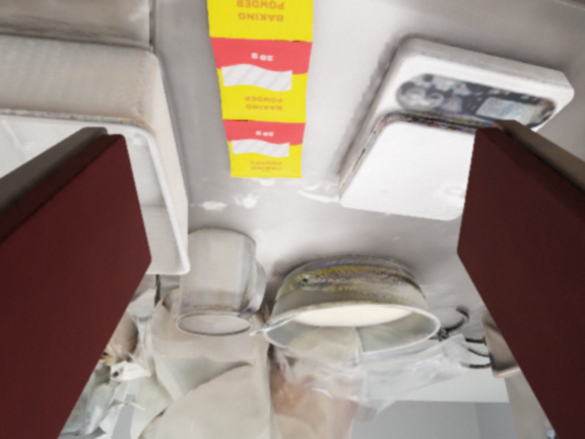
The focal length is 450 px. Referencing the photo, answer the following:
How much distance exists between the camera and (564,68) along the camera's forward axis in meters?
0.315

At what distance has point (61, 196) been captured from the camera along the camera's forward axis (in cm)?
5.3

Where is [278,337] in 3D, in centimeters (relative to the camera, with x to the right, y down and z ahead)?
(-2.0, 17.7, 67.9)

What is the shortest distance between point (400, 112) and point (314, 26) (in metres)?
0.086

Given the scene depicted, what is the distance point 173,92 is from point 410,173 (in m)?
0.197

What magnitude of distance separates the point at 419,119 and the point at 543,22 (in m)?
0.097

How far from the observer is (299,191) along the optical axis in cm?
46.0

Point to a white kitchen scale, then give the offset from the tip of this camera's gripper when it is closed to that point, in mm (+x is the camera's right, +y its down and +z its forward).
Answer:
(431, 89), offset (93, -85, 229)

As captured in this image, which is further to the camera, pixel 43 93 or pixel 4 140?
pixel 4 140

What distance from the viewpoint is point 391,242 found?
559 mm

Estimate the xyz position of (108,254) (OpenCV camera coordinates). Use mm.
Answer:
(-25, 5, 64)

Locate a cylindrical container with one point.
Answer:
(216, 251)

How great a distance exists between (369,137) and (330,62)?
66 mm

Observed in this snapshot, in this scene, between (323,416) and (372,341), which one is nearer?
(323,416)

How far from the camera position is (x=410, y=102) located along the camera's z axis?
0.315 m

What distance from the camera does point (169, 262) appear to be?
0.452 metres

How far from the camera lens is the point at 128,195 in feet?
0.234

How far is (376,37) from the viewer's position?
11.68 inches

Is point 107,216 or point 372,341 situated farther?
point 372,341
